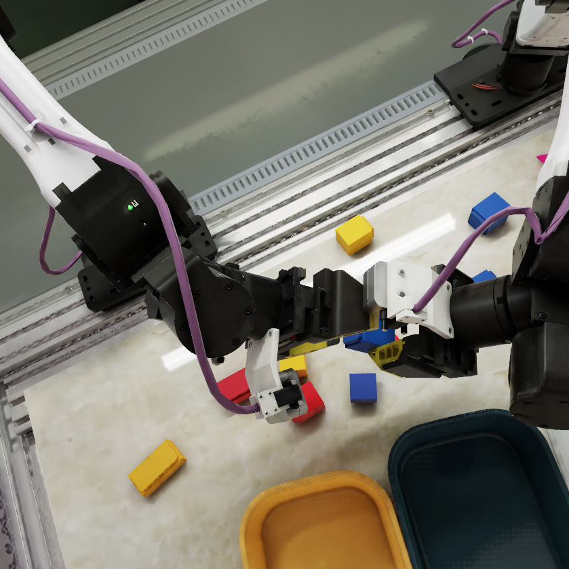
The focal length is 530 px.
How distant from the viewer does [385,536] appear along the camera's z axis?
0.579 metres

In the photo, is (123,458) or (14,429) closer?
(123,458)

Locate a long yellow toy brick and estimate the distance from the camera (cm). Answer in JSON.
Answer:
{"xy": [146, 476], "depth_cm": 62.3}

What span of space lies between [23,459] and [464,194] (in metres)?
0.724

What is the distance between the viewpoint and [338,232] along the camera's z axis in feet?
2.355

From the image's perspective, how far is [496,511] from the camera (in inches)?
22.70

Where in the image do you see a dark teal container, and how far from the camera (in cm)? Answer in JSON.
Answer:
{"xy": [507, 528], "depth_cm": 56.9}

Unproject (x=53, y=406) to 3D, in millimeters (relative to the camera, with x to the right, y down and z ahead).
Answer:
(-314, 166, 702)

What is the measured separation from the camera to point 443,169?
796mm

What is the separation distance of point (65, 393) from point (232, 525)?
290mm

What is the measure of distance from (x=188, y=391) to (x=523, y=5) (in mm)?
631

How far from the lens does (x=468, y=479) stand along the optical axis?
59.4cm

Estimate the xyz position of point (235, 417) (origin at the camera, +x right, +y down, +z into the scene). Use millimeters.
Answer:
(-62, 169, 663)

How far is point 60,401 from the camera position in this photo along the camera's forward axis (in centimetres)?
70.4

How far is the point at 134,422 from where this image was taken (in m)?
0.678

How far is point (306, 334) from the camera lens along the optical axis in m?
0.444

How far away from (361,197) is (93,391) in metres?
0.469

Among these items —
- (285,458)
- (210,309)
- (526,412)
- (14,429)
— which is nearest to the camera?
(210,309)

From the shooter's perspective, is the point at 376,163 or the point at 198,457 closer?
the point at 198,457
